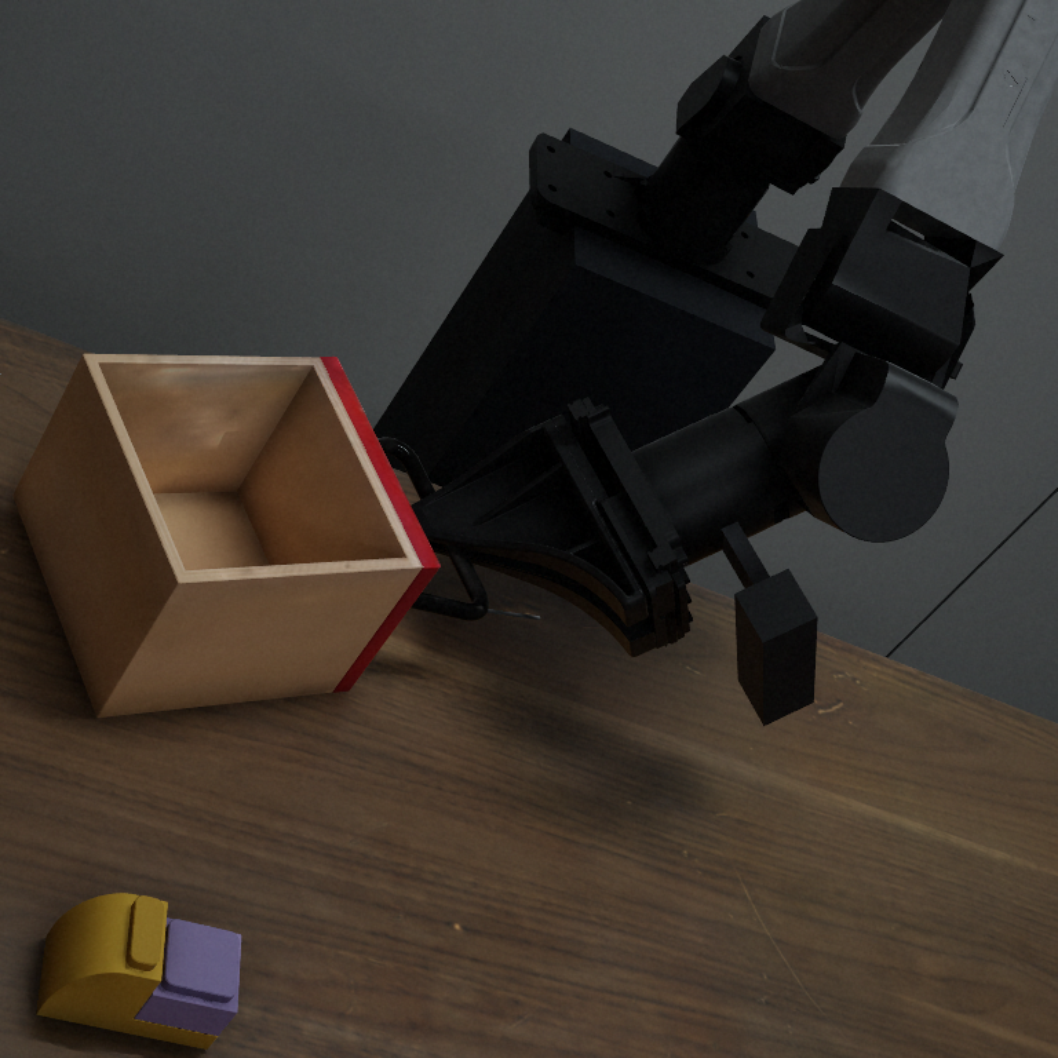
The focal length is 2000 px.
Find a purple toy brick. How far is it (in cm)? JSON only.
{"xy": [208, 970], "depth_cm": 69.9}
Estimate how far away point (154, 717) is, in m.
0.803
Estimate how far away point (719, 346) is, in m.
1.215
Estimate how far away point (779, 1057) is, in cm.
84.9
